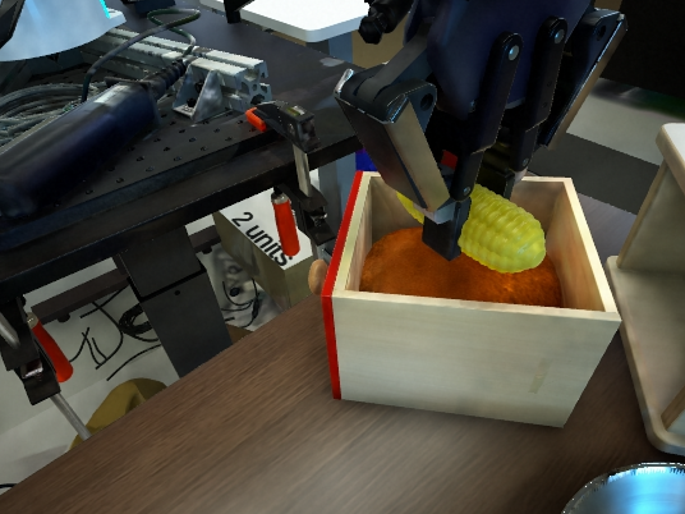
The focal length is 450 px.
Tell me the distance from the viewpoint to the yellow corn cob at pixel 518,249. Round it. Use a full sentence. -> The scene depth at the yellow corn cob at pixel 518,249 is 21 cm.
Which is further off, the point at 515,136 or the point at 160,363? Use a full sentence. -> Of the point at 515,136 and the point at 160,363, the one farther from the camera is the point at 160,363.
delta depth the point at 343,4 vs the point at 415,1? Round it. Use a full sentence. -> Subtracting the depth of the point at 415,1 from that of the point at 343,4 gives 74 cm.
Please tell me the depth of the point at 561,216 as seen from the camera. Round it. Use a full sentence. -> The point at 561,216 sits 27 cm from the camera.
